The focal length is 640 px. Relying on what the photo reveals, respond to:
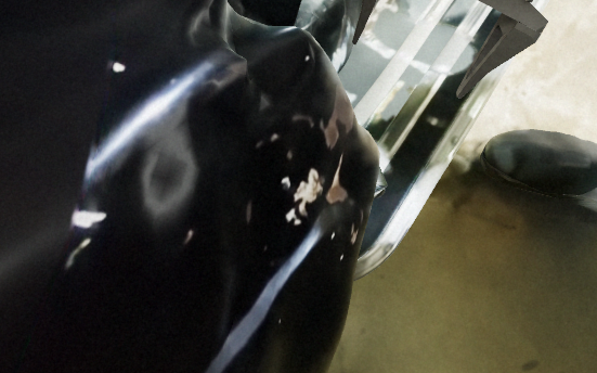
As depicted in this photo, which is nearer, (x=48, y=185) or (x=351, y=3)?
(x=48, y=185)

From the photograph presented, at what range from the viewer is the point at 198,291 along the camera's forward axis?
24.5cm

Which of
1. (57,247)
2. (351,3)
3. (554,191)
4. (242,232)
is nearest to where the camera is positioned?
(57,247)

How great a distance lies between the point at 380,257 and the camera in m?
0.536

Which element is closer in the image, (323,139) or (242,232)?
(242,232)

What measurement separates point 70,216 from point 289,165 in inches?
3.87

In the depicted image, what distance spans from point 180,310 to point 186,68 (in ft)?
0.297

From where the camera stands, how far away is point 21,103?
0.225 meters

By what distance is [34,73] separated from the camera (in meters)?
0.232

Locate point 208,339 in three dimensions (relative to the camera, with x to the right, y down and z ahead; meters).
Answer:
(-0.036, 0.061, 0.259)

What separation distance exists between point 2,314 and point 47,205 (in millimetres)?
37

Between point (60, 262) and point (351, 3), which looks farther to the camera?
point (351, 3)

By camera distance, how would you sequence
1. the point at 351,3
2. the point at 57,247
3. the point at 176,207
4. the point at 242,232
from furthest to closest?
the point at 351,3 > the point at 242,232 > the point at 176,207 > the point at 57,247

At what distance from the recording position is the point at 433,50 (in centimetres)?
64.6

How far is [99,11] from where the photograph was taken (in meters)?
0.255

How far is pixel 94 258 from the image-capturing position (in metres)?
0.218

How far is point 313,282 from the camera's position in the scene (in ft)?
1.031

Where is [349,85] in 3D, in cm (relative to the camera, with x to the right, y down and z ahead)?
(5.1, -10.1, 63.8)

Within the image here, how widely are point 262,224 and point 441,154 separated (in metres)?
0.330

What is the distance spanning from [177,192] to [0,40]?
8.9 cm

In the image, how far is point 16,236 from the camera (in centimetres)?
20.7

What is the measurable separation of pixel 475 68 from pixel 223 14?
288 mm

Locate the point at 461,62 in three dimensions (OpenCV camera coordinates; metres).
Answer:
(0.161, -0.123, 0.633)
